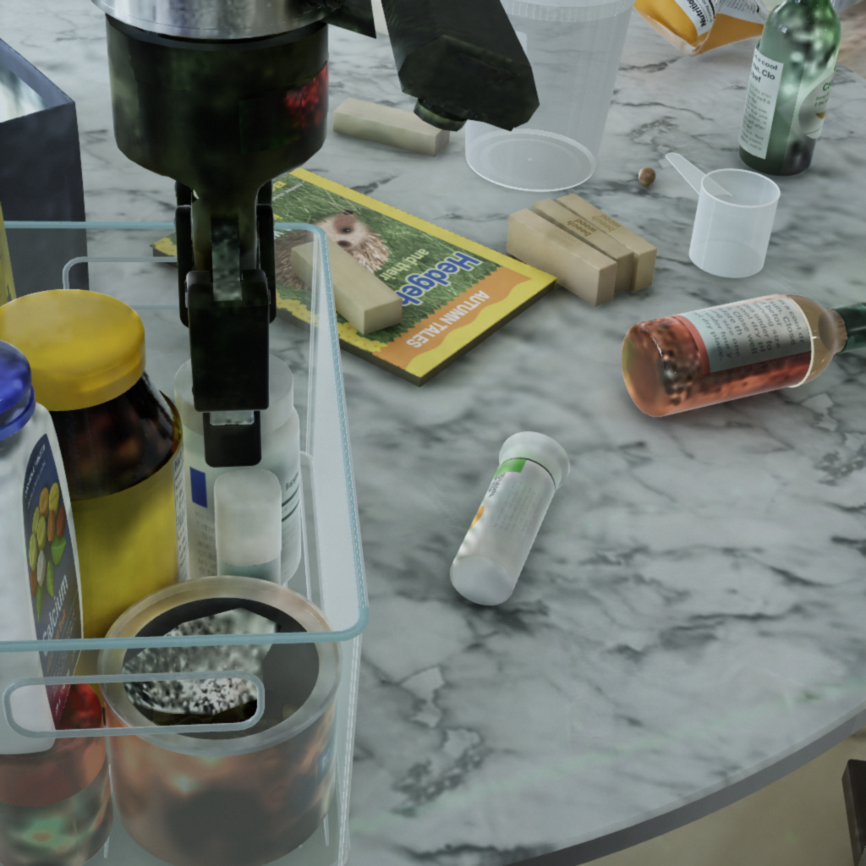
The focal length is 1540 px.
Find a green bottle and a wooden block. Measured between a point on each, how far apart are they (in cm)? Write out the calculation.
Green bottle: at (796, 79), depth ≈ 97.3 cm
Wooden block: at (354, 112), depth ≈ 101.8 cm
Difference in the image plane ≈ 28.1 cm
Depth difference = 101.8 - 97.3 = 4.5 cm
Total distance = sqrt(difference in the image plane^2 + depth difference^2) = sqrt(28.1^2 + 4.5^2) = 28.5 cm
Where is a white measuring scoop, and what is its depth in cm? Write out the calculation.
Position in the image: (733, 196)
Opposite edges: (700, 268), (724, 169)
Span in pixels = sqrt((724 - 700)^2 + (268 - 169)^2) = 102 px
Real span ≈ 6.1 cm
Depth = focal length * real span / span in pixels = 1540 * 6.1 / 102 = 92.1 cm
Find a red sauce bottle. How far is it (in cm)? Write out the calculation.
Position in the image: (662, 358)
Opposite edges: (736, 301), (755, 394)
Span in pixels = sqrt((755 - 736)^2 + (394 - 301)^2) = 95 px
Real span ≈ 4.8 cm
Depth = focal length * real span / span in pixels = 1540 * 4.8 / 95 = 77.8 cm
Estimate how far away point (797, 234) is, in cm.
95.7
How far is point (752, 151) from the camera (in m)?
1.013
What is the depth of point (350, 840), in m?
0.572
